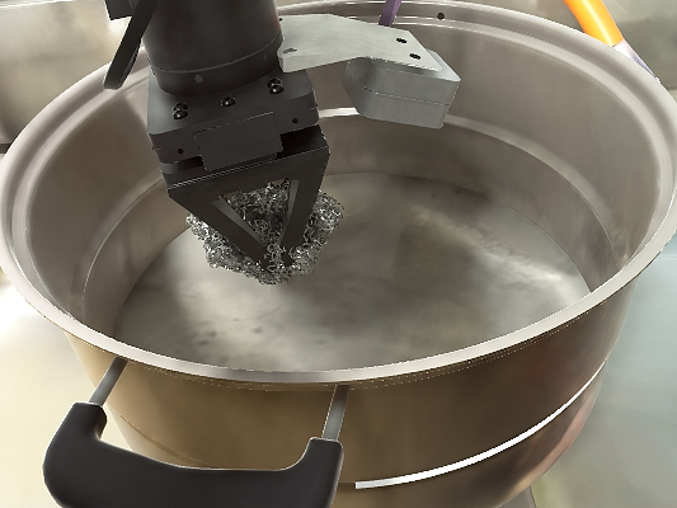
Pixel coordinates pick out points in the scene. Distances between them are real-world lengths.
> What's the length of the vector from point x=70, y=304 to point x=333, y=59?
18.7 cm
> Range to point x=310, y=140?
27.2 cm
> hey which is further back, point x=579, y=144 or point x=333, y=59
point x=579, y=144
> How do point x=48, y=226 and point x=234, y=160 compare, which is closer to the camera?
point x=234, y=160
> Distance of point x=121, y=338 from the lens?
39.4 cm
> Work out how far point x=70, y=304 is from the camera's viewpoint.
33.7 cm
